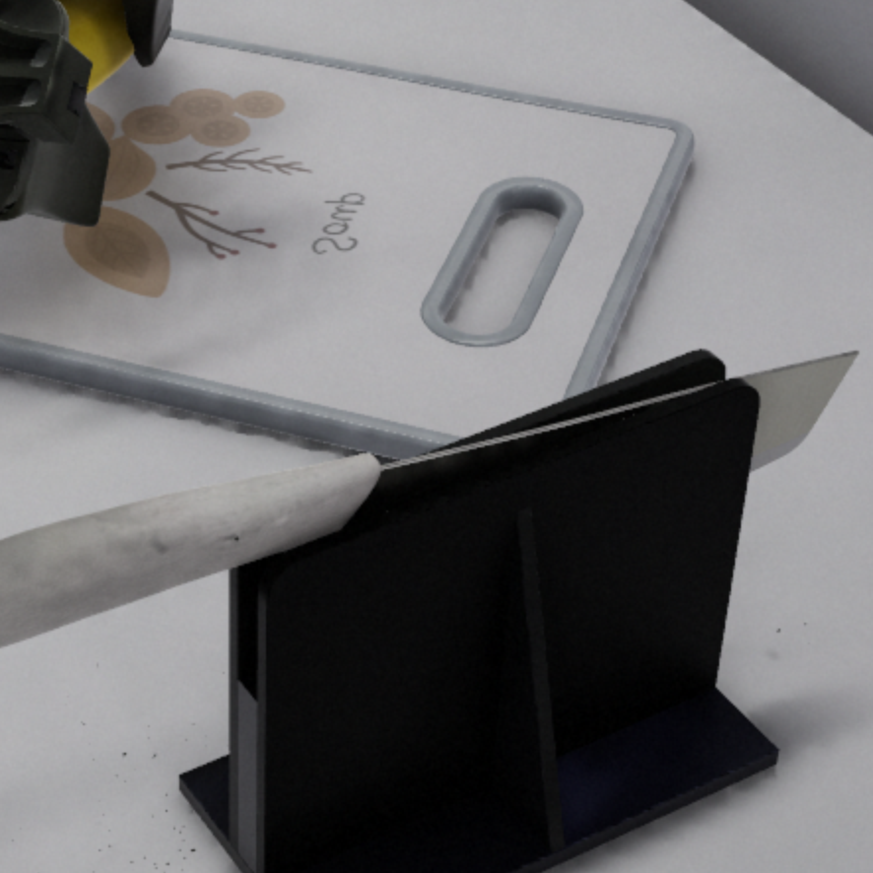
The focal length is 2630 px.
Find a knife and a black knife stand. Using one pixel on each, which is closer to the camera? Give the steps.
Knife: at (48, 572), depth: about 62.3 cm
Black knife stand: at (590, 672), depth: about 75.2 cm
Depths: 62.3 < 75.2
Closer: knife
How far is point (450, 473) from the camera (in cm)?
68.4
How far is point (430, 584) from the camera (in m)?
0.693
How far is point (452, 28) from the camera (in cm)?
110.5
